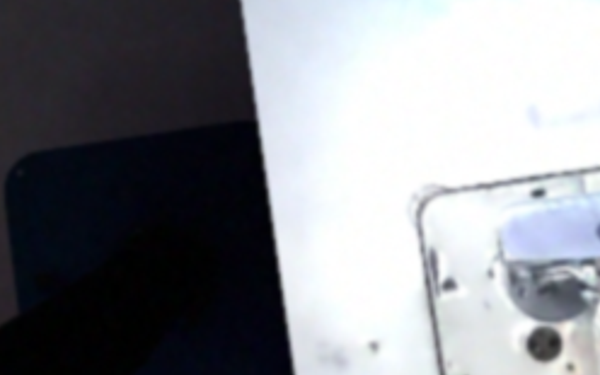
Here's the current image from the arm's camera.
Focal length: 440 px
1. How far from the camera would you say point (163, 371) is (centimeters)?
88.9
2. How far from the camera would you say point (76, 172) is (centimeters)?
84.7
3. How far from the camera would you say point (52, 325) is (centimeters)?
50.8
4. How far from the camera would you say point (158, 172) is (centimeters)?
83.6
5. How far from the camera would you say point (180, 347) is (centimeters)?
88.0
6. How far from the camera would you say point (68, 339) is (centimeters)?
50.3
